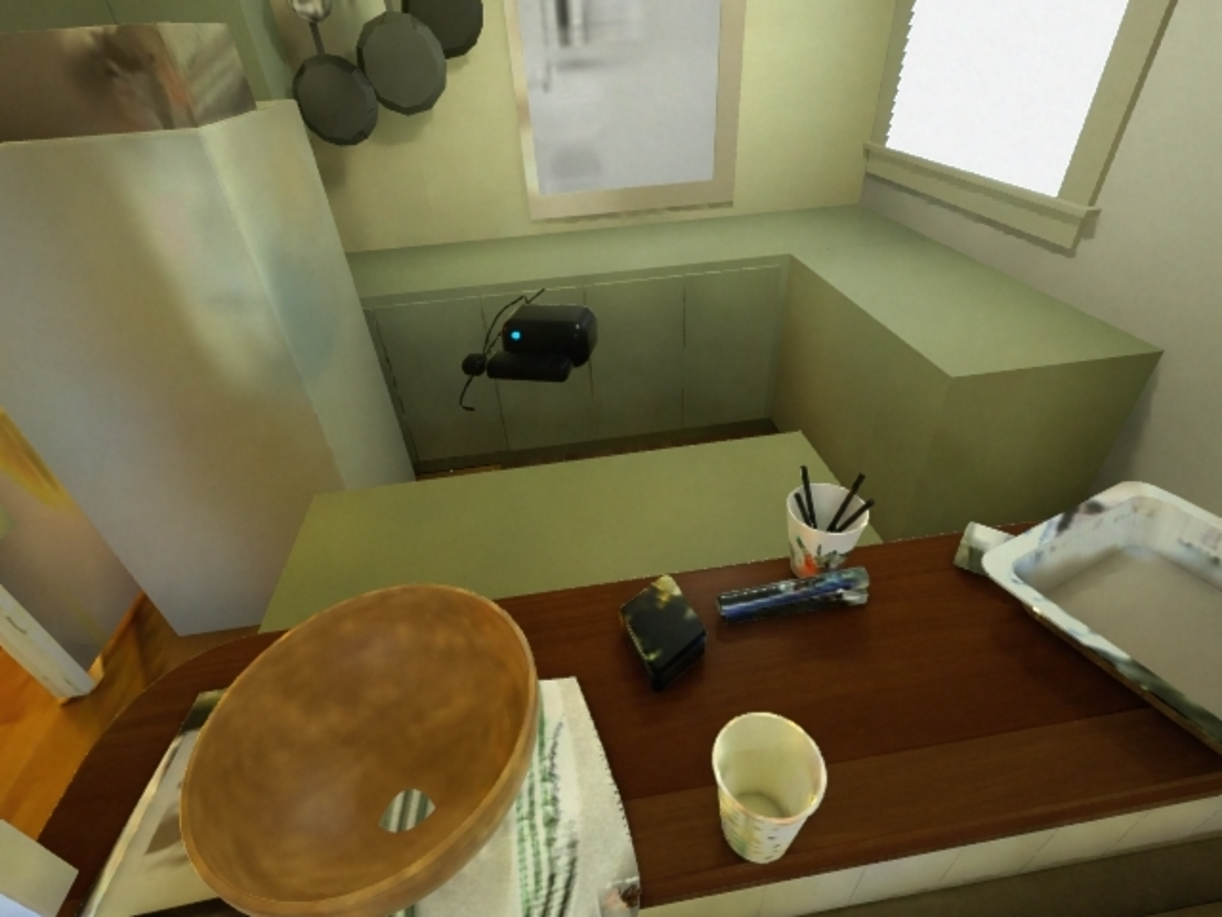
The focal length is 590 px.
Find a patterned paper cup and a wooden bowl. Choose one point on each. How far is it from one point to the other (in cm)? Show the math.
Patterned paper cup: at (747, 761), depth ≈ 53.0 cm
Wooden bowl: at (308, 820), depth ≈ 52.3 cm
Difference across the image ≈ 39.4 cm
Depth difference = 53.0 - 52.3 = 0.7 cm
Distance = sqrt(difference across the image^2 + depth difference^2) = sqrt(39.4^2 + 0.7^2) = 39.4 cm
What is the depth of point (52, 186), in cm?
124.0
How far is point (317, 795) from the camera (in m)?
0.543
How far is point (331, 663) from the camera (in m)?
0.599
